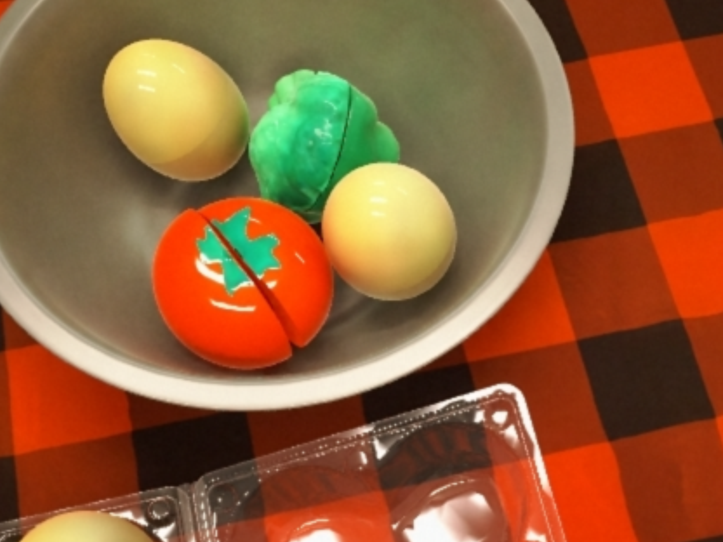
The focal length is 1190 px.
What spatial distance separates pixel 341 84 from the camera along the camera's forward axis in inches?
16.34

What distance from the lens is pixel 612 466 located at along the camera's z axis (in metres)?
0.401

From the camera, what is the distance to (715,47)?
0.483m

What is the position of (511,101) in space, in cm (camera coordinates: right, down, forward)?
(5.1, -5.8, 40.6)

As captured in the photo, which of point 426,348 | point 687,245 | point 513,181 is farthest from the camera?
point 687,245

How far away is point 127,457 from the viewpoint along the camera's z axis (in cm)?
41.0

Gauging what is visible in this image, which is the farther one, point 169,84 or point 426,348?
point 169,84

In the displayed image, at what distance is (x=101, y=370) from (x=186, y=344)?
60mm

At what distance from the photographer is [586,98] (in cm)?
47.3

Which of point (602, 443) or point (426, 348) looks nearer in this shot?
point (426, 348)

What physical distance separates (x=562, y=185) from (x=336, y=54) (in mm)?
129

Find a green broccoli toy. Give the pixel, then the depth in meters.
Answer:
[310,118], 0.412 meters

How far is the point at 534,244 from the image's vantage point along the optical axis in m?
0.359

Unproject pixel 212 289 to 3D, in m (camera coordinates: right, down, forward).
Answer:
(-0.048, 0.006, 0.390)

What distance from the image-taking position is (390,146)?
42.9 centimetres

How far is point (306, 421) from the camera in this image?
0.413 meters

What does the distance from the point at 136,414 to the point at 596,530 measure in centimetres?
16.4

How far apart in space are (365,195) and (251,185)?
0.089m
